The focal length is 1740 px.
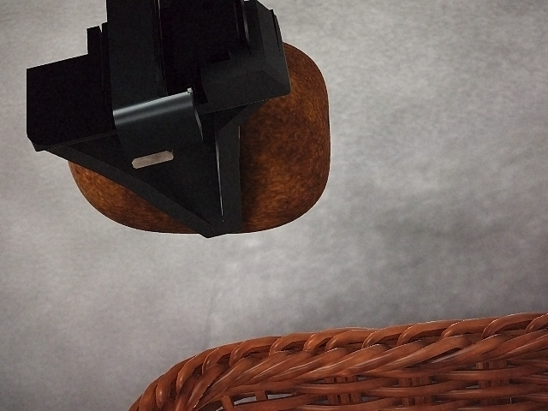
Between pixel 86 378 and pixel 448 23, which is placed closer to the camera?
pixel 86 378

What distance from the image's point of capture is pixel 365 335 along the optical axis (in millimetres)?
469

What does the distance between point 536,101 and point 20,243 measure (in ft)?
0.64

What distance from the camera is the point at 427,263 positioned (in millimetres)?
577

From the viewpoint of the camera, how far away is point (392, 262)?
0.58 m

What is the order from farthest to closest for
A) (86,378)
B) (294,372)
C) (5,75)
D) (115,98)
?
(5,75), (86,378), (294,372), (115,98)

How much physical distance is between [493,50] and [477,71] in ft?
0.05

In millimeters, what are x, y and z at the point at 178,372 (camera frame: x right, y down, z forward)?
(-25, 44, 462)

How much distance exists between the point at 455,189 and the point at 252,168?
6.21 inches

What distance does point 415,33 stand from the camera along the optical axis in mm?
666

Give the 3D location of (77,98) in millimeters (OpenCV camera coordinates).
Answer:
(-46, -25, 404)

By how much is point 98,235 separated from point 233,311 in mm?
60

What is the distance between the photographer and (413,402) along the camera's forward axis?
47.2cm

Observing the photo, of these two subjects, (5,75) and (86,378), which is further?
(5,75)

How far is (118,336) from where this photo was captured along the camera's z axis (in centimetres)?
55.8

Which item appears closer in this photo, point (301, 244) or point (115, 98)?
point (115, 98)

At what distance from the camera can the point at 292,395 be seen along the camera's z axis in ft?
1.54

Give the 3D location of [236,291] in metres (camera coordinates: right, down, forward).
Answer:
(-0.012, 0.028, 0.571)

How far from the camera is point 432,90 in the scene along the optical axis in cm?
64.2

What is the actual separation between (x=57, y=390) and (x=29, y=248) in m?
0.07

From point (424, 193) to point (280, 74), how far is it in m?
0.22

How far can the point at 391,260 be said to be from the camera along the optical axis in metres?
0.58

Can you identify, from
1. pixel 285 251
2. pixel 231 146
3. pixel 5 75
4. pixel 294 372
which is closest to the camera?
pixel 231 146
